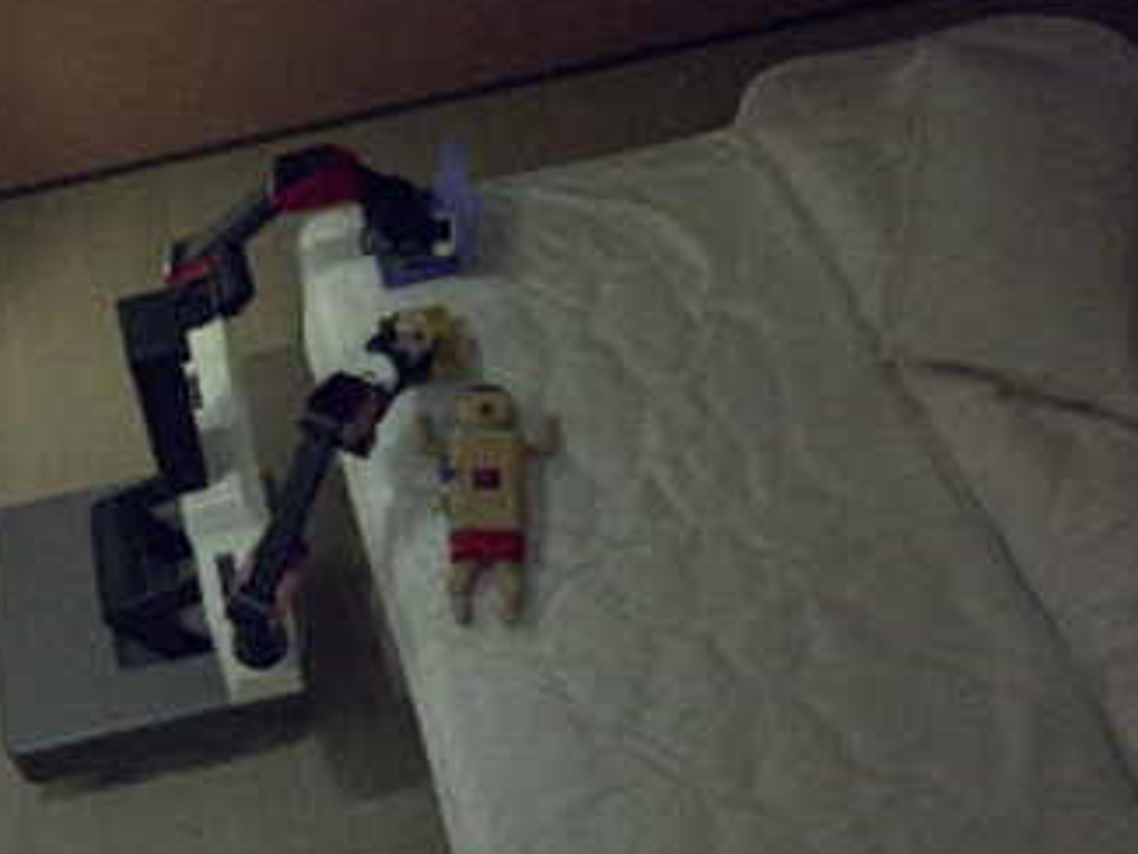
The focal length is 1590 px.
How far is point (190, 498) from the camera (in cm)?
267.7
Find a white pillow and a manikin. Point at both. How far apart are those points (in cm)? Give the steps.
White pillow: at (1038, 197), depth ≈ 278.9 cm
Manikin: at (481, 533), depth ≈ 259.8 cm
Difference across the image ≈ 114.0 cm
Depth difference = 278.9 - 259.8 = 19.1 cm
Straight-line distance = √(difference across the image² + depth difference²) = √(114.0² + 19.1²) = 115.6 cm
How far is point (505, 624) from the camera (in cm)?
256.2
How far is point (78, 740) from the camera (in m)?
2.85
